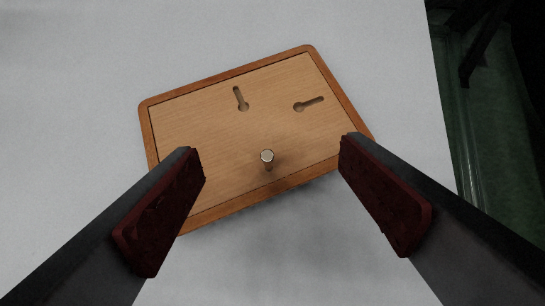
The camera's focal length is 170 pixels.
The 3D distance between the spot at pixel column 352, row 251 and the spot at pixel column 264, row 24 comes to 255 mm.
In this image, the depth of the spot at pixel column 352, row 251 is roughly 130 mm.
The spot at pixel column 272, row 80 sits 155 mm from the camera.
The Euclidean distance from the spot at pixel column 116, row 191 to the spot at pixel column 235, row 302 measures 136 mm.
The distance between the lens and the spot at pixel column 264, row 24 is 208 mm.
